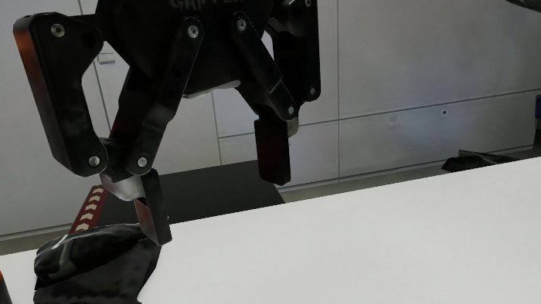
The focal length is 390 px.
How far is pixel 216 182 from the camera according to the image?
1.571m

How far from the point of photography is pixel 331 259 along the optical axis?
16.28 inches

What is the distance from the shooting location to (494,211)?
488 millimetres

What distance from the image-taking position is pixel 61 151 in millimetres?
143

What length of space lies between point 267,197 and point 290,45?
1190 mm

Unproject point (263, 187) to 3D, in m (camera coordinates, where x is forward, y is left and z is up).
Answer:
(1.489, 0.028, -0.137)

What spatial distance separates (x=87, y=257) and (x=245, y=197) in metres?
1.021

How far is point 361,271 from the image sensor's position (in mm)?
392

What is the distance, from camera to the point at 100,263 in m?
0.420

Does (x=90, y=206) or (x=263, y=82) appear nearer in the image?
(x=263, y=82)

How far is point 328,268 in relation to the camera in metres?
0.400

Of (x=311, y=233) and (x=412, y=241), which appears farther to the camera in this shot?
(x=311, y=233)

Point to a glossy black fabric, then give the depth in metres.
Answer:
(65, 256), 0.392 metres

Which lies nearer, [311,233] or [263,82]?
[263,82]

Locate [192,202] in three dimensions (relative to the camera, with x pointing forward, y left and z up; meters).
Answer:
(1.412, 0.291, -0.188)

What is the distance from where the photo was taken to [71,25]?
0.428 ft

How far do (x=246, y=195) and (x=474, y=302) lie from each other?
44.20 inches

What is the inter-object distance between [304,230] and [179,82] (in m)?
0.348
